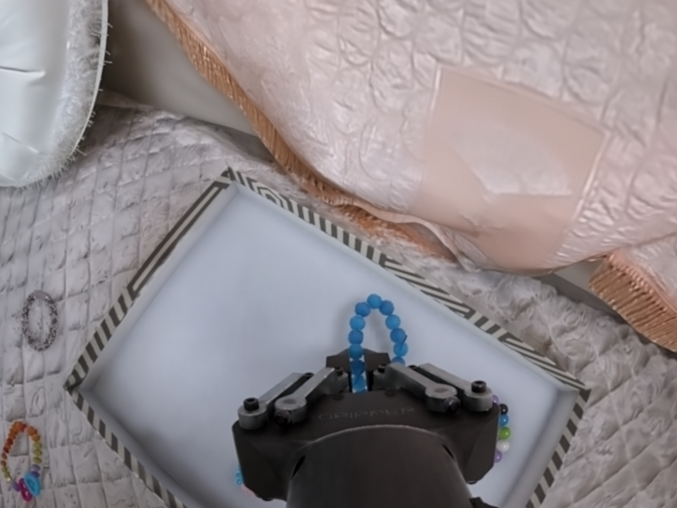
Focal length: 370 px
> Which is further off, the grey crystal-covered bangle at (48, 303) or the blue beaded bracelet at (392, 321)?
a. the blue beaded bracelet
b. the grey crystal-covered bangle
b.
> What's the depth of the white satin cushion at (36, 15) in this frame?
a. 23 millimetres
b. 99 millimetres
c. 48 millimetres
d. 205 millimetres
d.
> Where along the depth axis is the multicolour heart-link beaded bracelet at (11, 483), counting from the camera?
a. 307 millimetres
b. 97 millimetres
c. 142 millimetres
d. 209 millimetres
d.
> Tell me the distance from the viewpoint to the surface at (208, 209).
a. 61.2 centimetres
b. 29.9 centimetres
b.
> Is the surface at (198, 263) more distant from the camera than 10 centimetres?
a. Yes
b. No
a.
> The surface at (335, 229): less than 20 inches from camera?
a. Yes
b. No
a.
